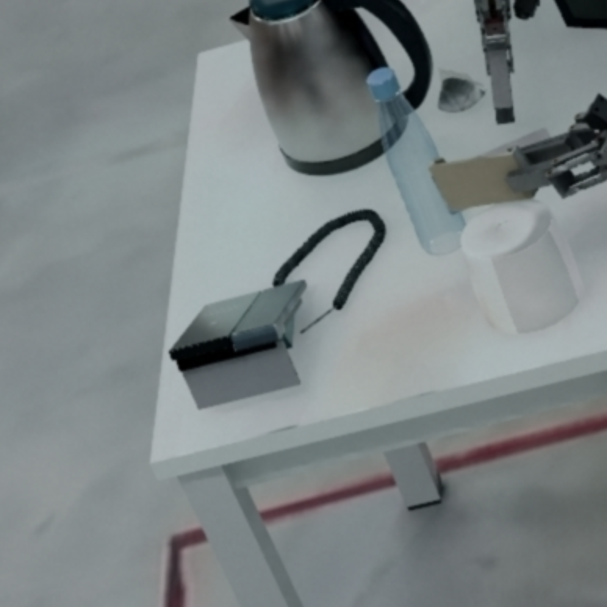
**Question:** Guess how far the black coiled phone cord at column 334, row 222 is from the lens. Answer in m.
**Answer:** 3.45 meters

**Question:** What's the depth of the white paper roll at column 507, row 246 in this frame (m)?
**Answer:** 3.13 meters

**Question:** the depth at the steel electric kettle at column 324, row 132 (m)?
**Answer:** 3.50 meters

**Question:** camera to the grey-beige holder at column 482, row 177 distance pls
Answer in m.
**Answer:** 3.12 meters

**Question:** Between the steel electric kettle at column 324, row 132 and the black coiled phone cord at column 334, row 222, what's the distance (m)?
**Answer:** 0.12 meters

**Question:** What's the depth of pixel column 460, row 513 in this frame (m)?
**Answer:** 4.22 meters

